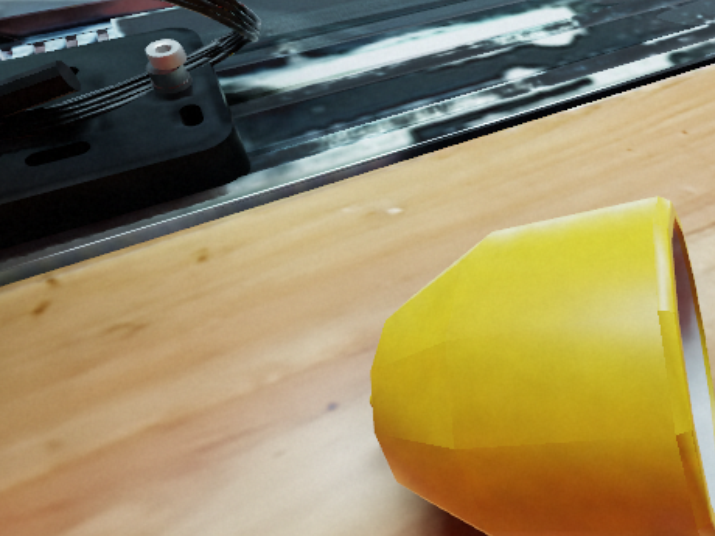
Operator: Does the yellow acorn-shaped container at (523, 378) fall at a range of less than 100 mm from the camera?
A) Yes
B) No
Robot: A)
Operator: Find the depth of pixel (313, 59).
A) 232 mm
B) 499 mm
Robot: A)
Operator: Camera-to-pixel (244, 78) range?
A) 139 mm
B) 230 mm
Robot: B)
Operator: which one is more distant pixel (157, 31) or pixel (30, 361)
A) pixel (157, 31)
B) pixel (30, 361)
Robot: A)
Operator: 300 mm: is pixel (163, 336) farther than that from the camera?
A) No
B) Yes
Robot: A)
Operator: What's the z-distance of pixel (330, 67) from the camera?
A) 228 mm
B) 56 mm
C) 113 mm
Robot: A)
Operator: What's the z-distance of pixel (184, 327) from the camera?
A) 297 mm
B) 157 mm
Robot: B)
